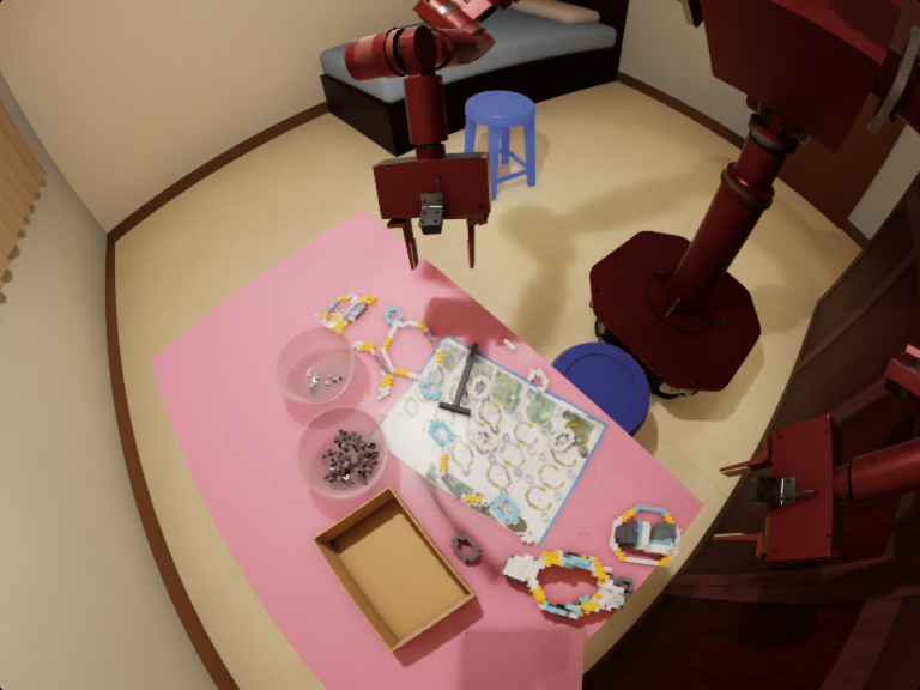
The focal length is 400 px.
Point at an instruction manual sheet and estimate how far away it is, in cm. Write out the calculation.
Position in the image: (525, 448)
Endpoints: (408, 388), (574, 486)
Size in pixels = sqrt((574 - 408)^2 + (486 - 388)^2) = 193 px
Actual size: about 29.7 cm
Depth = focal length * actual size / size in pixels = 400 * 29.7 / 193 = 61.6 cm
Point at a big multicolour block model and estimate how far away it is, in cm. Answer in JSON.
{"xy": [519, 570], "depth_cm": 44.2}
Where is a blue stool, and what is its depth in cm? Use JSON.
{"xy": [491, 107], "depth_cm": 142.1}
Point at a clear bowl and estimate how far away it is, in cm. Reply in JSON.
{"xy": [338, 361], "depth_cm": 65.3}
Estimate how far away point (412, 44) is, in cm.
34.5
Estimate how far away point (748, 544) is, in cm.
69.0
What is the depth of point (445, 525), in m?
0.516
